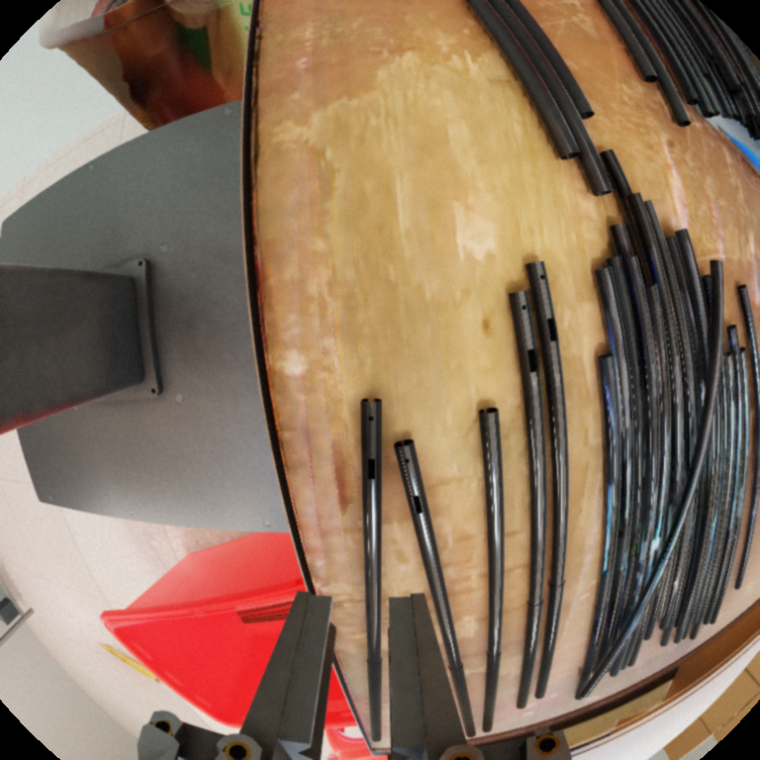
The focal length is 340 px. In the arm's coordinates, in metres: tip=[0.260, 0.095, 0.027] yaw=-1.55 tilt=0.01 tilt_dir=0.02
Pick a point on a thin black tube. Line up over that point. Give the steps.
Thin black tube: at (370, 522)
Where the gripper would land: (366, 534)
Offset right in the image ≈ 0.002 m
Offset up in the image ≈ 0.008 m
Image right, in the arm's axes = (cos(yaw), sin(yaw)) = (cos(-1.55), sin(-1.55)) = (0.021, -1.000)
Image up, in the arm's axes = (-sin(yaw), cos(yaw)) = (1.000, 0.021)
Move = offset right × image right + offset up × image up = 0.002 × (0.021, -1.000) + 0.008 × (1.000, 0.021) = (0.008, -0.002) m
Goal = tip + move = (0.260, 0.095) + (0.008, -0.002) = (0.268, 0.093) m
Distance to move = √(0.008² + (-0.002)²) = 0.008 m
Lined up already (within 0.02 m)? 0.008 < 0.02, so yes
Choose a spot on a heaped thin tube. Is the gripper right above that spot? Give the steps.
Heaped thin tube: at (636, 509)
Where the gripper would land: (366, 534)
Offset right in the image ≈ 0.158 m
Offset up in the image ≈ -0.001 m
Image right, in the arm's axes = (cos(yaw), sin(yaw)) = (cos(-1.55), sin(-1.55)) = (0.021, -1.000)
Image up, in the arm's axes = (-sin(yaw), cos(yaw)) = (1.000, 0.021)
Move = offset right × image right + offset up × image up = 0.158 × (0.021, -1.000) + (-0.001) × (1.000, 0.021) = (0.002, -0.158) m
Goal = tip + move = (0.260, 0.095) + (0.002, -0.158) = (0.262, -0.063) m
Distance to move = √(0.002² + (-0.158)²) = 0.158 m
Lined up (within 0.02 m)? 0.158 ≥ 0.02, so no
